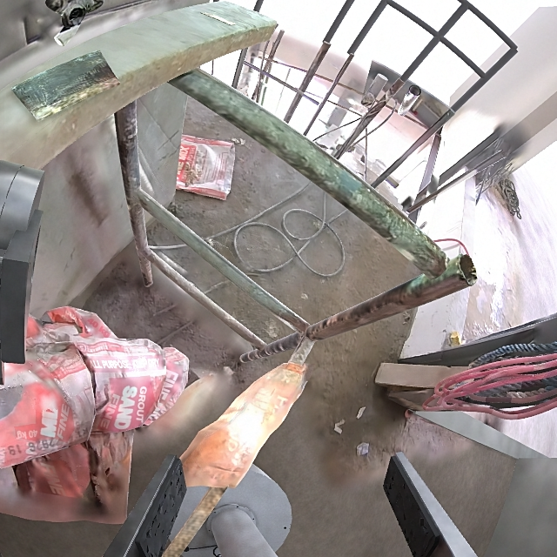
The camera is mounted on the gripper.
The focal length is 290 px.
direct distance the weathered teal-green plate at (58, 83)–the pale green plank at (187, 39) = 160 millimetres
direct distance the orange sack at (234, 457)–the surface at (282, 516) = 724 millimetres
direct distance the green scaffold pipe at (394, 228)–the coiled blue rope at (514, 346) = 934 millimetres
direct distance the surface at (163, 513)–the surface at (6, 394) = 702 millimetres
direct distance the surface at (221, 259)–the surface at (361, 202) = 429 millimetres
